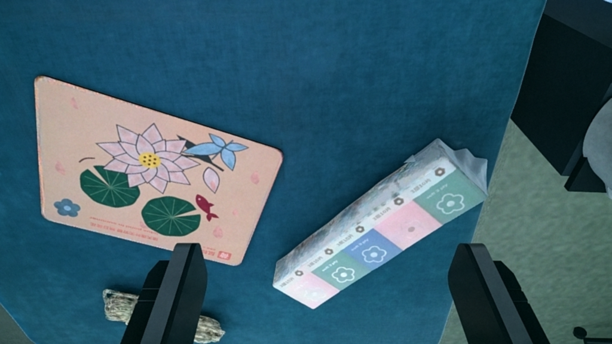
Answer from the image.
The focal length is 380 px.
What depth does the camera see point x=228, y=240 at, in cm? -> 50.2 centimeters
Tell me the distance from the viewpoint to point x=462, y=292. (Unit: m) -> 0.123 meters
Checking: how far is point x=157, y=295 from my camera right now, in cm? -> 10.7 centimeters
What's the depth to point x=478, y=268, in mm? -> 114 millimeters
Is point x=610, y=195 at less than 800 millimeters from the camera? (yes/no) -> yes
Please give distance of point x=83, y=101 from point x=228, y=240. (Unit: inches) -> 9.2 inches
